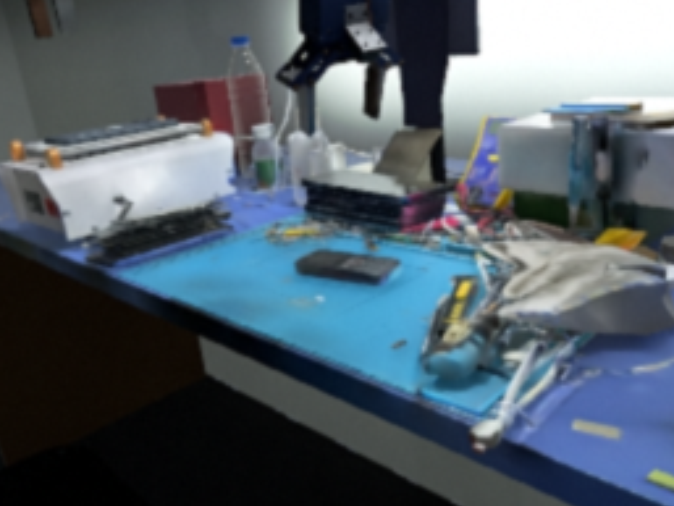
The white screen separator machine at (169, 174) and the beige cloth rag at (641, 308) sit about sixty-two centimetres from each other.
The spot at (397, 360) appears at a camera distance of forty-three centimetres.
Of the spot at (357, 45) and the beige cloth rag at (641, 308), the lower depth value goes to the beige cloth rag at (641, 308).
In the depth comparison of the white screen separator machine at (169, 174) and the spot at (607, 179), the closer one is the spot at (607, 179).
Relative to the camera, the repair mat at (399, 308) sits at a depth of fifty-two centimetres.
Going straight from the spot at (371, 45) to the repair mat at (399, 308) covers twenty-six centimetres.
From the viewpoint of this photo, the spot at (371, 45) is sixty-one centimetres away.
The straight-line distance between the spot at (316, 342) and the spot at (397, 360) is seven centimetres.
